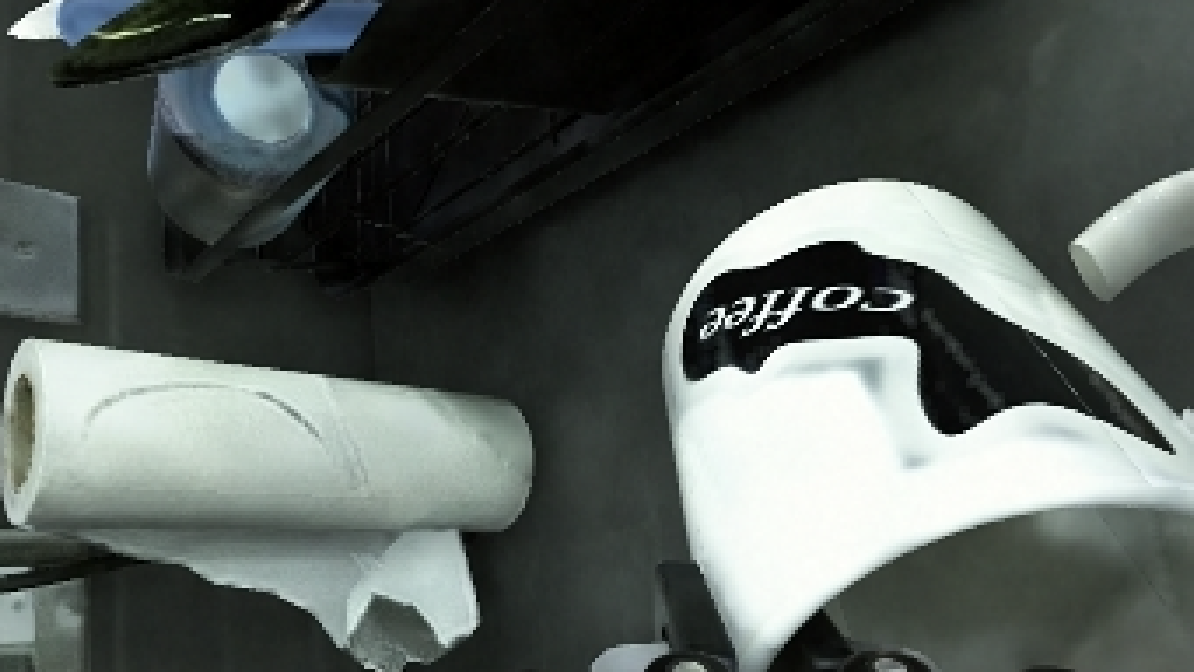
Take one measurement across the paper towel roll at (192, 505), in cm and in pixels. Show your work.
Actual span: about 18.6 cm
Edges: (0, 481), (471, 541)
Span in pixels = sqrt((471 - 0)^2 + (541 - 481)^2) = 475 px
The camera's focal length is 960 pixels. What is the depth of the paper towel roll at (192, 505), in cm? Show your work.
Distance = focal length * actual span / span in pixels = 960 * 18.6 / 475 = 37.6 cm
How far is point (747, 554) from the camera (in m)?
0.14
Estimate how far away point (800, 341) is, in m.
0.16
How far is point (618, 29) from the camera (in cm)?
30.1
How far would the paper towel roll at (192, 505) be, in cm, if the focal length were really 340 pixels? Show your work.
Distance = focal length * actual span / span in pixels = 340 * 18.6 / 475 = 13.3 cm
